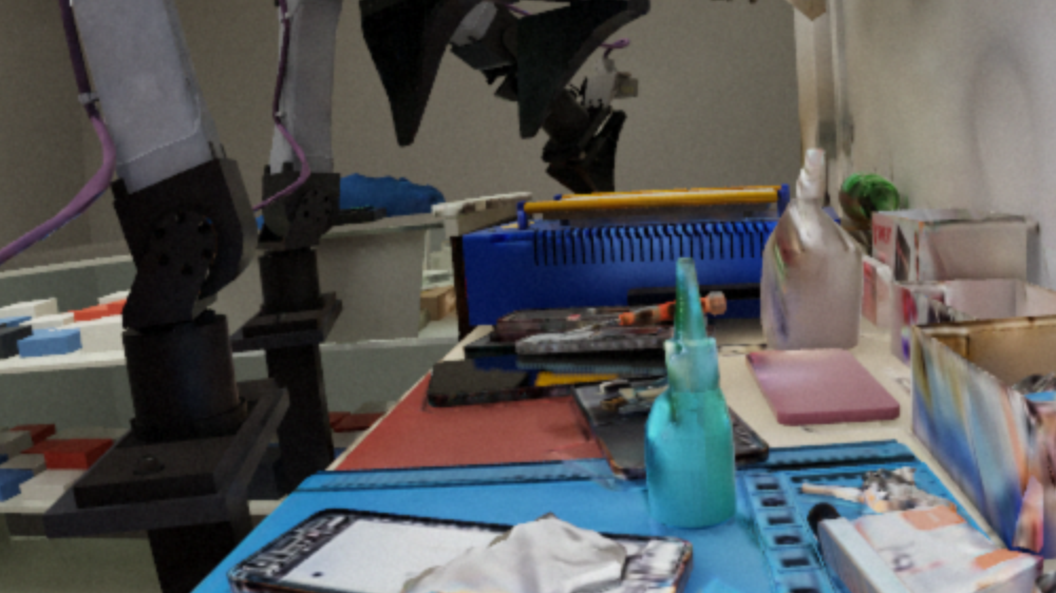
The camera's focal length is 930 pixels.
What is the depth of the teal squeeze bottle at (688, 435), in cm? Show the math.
True size: about 7.5 cm
Edges: (683, 336), (693, 529)
Apparent size = sqrt((693 - 683)^2 + (529 - 336)^2) = 193 px
Depth = focal length * true size / apparent size = 930 * 7.5 / 193 = 36.1 cm
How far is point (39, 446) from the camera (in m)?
1.421
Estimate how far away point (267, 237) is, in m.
0.914
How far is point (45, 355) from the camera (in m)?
1.173
